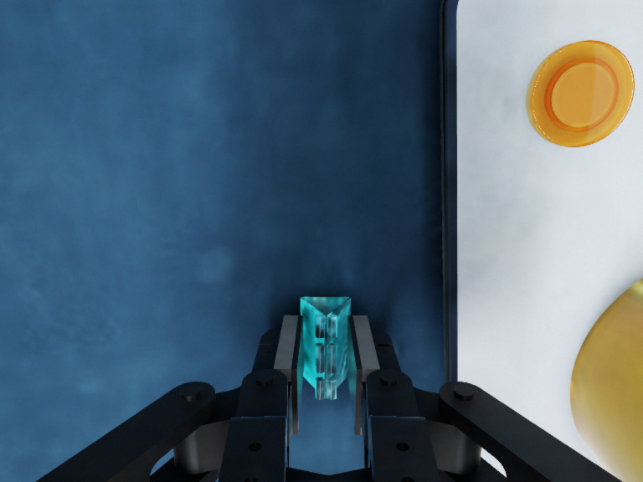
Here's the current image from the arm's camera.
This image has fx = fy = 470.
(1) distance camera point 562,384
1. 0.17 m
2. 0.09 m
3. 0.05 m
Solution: 1
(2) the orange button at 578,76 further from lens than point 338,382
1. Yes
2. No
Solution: 2
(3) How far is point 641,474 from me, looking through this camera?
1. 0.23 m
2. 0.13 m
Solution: 2
